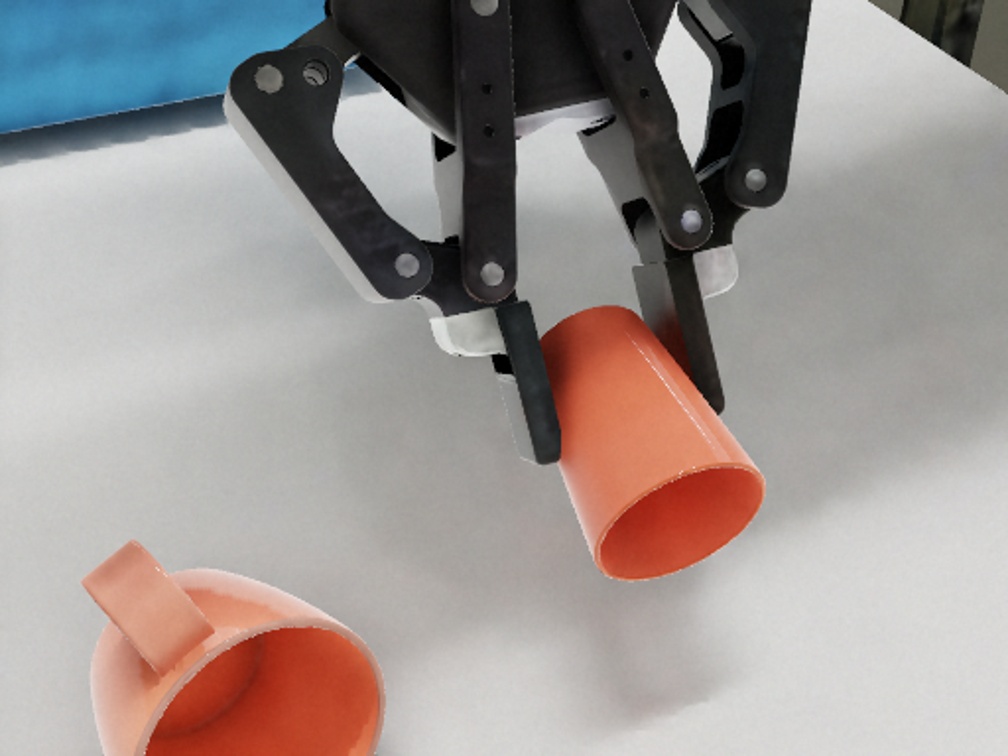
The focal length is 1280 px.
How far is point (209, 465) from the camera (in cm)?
36.2
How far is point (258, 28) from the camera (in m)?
0.491
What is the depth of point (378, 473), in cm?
35.9
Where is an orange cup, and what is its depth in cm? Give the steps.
Pixel: (666, 514)
Edge pixels: (567, 490), (698, 391)
Size in the image = √((698 − 567)² + (490 − 391)²) = 164 px
True size ≈ 3.6 cm
Depth = focal length × true size / size in the image = 1280 × 3.6 / 164 = 28.1 cm
